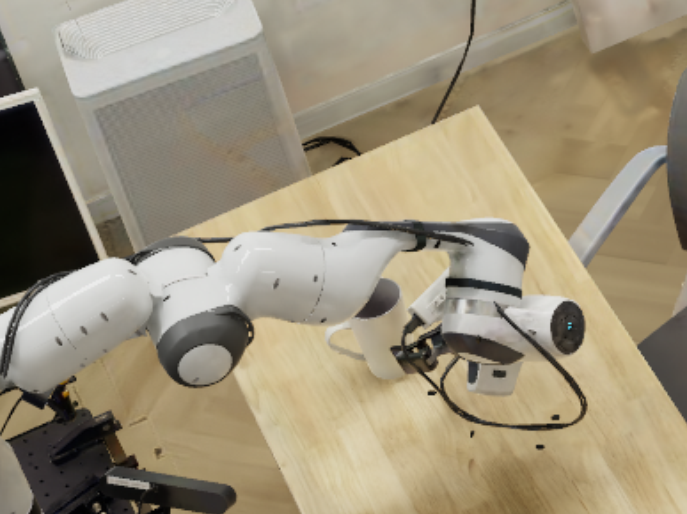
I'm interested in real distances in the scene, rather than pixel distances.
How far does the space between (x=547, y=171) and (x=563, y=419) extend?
4.848ft

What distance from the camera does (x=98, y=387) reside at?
18.590 ft

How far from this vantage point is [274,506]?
17.536ft

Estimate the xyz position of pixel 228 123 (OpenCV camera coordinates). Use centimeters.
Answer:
(-19.9, -23.1, 555.6)

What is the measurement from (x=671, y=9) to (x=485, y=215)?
141.2 cm

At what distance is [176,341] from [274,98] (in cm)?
166.8

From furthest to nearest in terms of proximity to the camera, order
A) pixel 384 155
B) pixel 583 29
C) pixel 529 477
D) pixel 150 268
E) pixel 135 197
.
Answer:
pixel 583 29 > pixel 135 197 > pixel 384 155 > pixel 529 477 > pixel 150 268

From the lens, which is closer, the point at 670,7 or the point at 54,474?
the point at 54,474

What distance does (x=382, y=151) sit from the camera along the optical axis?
4869 millimetres

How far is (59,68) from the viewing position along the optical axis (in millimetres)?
5774

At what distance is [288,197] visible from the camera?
4.846 meters

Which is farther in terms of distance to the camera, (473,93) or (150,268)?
(473,93)

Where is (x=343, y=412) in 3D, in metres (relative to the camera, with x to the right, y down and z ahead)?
(0.000, 0.216, 4.479)

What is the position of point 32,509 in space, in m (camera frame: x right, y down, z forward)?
(-0.398, 0.324, 4.132)

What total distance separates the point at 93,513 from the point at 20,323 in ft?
1.560

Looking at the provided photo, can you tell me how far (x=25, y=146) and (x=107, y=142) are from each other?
0.140m

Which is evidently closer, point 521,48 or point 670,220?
point 670,220

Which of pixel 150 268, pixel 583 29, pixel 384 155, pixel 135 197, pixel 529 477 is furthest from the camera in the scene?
pixel 583 29

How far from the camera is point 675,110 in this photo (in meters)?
4.656

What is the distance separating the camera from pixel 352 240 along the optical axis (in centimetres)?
403.5

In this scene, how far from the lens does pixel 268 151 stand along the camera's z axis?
221.11 inches

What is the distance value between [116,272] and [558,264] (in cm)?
87.4

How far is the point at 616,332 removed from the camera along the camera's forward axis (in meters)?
4.458
